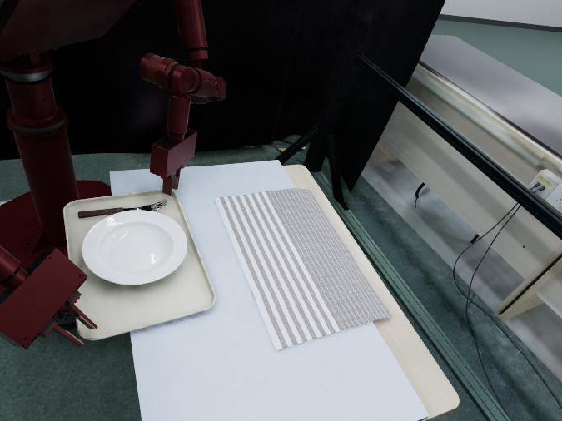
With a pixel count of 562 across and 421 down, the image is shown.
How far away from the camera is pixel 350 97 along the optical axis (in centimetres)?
214.0

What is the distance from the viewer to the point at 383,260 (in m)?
1.922

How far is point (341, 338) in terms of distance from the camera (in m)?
0.826

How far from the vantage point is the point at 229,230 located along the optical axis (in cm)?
98.1

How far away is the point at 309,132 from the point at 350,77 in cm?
37.2

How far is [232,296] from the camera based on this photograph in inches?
33.28

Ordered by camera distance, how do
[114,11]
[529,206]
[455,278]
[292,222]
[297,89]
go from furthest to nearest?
[297,89] > [455,278] > [529,206] > [292,222] > [114,11]

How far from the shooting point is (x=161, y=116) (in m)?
2.053

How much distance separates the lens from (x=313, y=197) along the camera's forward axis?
3.815ft

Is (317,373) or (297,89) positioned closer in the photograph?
(317,373)

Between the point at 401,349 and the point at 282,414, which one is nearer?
the point at 282,414

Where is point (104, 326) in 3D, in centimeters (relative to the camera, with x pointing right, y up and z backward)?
(-33.3, -21.9, -73.4)

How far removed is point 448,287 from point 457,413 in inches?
24.02

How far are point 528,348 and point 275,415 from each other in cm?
153.8

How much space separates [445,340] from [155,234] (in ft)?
4.365

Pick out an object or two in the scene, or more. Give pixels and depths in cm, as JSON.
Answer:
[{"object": "white round plate", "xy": [127, 254], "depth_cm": 85.0}, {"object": "fork", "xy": [92, 214], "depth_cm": 91.2}]

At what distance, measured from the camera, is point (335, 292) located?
2.977 feet

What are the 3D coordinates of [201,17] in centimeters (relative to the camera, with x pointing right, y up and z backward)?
(-21.7, 53.0, -106.7)
